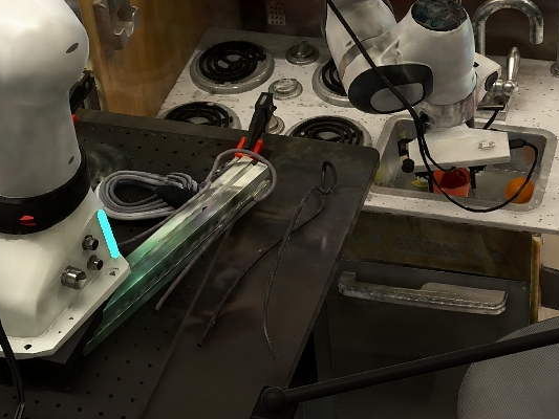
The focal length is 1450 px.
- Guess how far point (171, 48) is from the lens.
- 2.25 metres
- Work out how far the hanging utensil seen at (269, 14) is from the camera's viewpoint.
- 2.27 metres
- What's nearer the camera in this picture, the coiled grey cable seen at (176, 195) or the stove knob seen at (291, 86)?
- The coiled grey cable
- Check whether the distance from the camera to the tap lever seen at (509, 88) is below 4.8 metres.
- Yes
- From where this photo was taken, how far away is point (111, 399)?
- 1.54 metres
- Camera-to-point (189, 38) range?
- 2.32 metres
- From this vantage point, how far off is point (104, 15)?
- 1.96 metres
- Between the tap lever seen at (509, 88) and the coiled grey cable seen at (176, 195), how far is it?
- 0.62 metres
